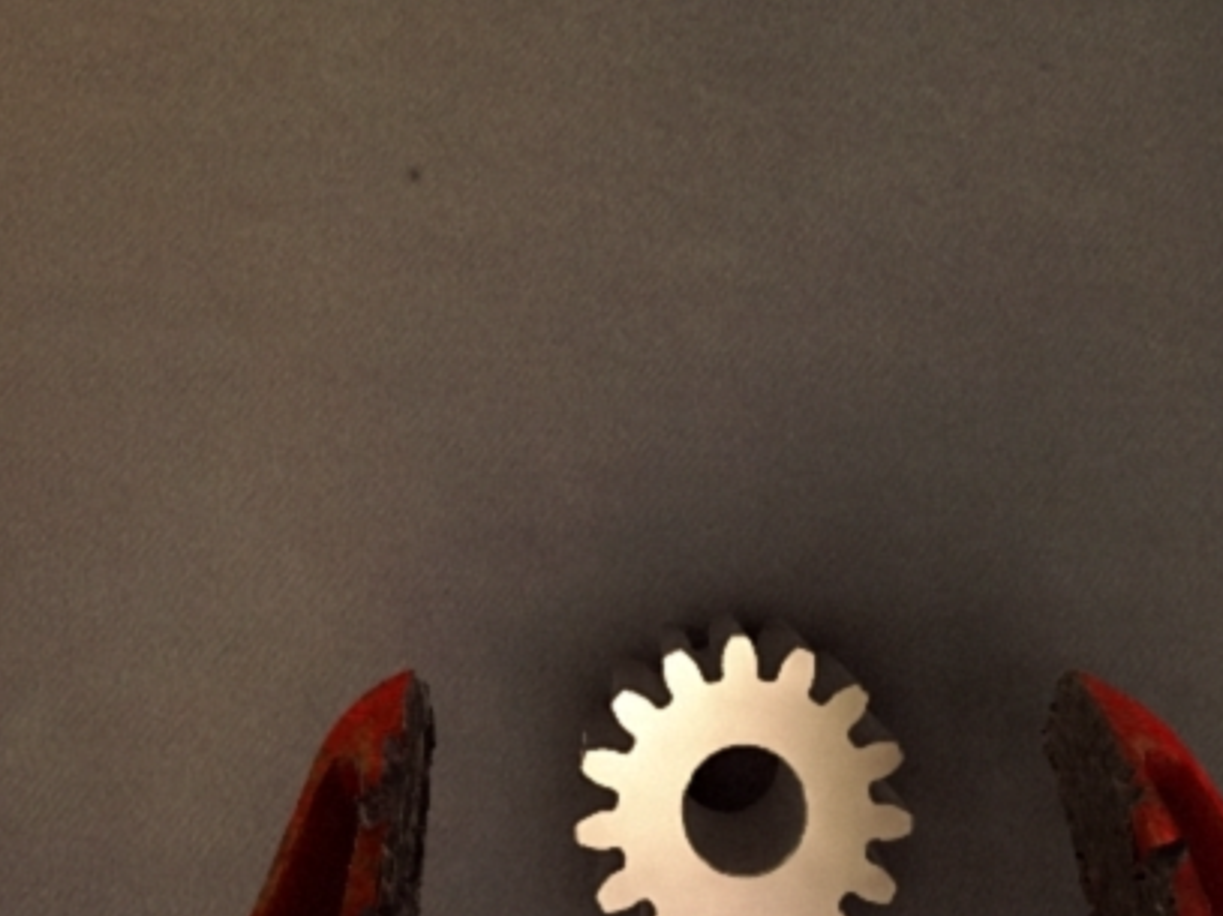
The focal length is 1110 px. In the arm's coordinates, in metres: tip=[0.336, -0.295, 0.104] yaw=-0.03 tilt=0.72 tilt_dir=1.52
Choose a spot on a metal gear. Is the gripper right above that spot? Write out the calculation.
Metal gear: pixel (788, 713)
Spot straight below the gripper: (708, 638)
Gap right in the image ≈ 0.009 m
Gap up in the image ≈ -0.006 m
Image right, in the arm's axes = (cos(yaw), sin(yaw)) = (cos(-0.03), sin(-0.03)) = (1.000, -0.030)
Image up, in the arm's axes = (-sin(yaw), cos(yaw)) = (0.030, 1.000)
Move = gap right × image right + gap up × image up = 0.009 × (1.000, -0.030) + (-0.006) × (0.030, 1.000) = (0.009, -0.006) m
New position = tip + move = (0.336, -0.295) + (0.009, -0.006) = (0.345, -0.301) m
Distance to move = √(0.009² + (-0.006)²) = 0.011 m
Lined up (within 0.02 m)? 0.011 < 0.02, so yes
